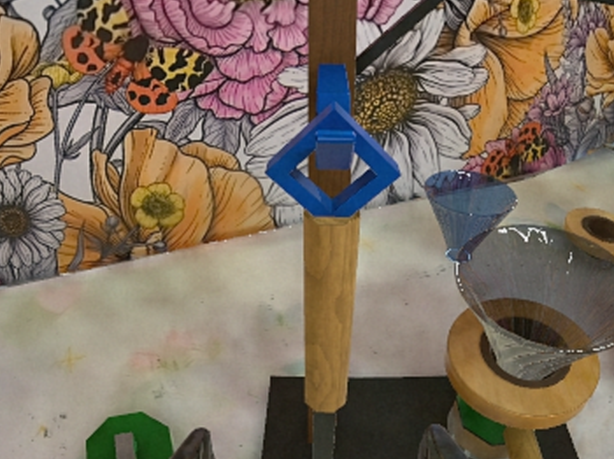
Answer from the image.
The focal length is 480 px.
From the grey ribbed glass dripper at (542, 321) to the blue dripper at (458, 216) it is 171 mm.
The z-distance from the camera to the grey ribbed glass dripper at (542, 321) is 275 mm.
When the blue dripper at (458, 216) and the surface at (602, 212) are compared by distance to the camera, the closer is the blue dripper at (458, 216).
Taking depth into account, the surface at (300, 375) and the surface at (602, 212) are 426 mm apart.
A straight line from the surface at (407, 323) to the surface at (155, 407) would be 228 mm long.
The surface at (271, 323) and the surface at (85, 395) sit about 174 mm from each other.
The estimated depth of the surface at (407, 323) from the camera is 419 mm.
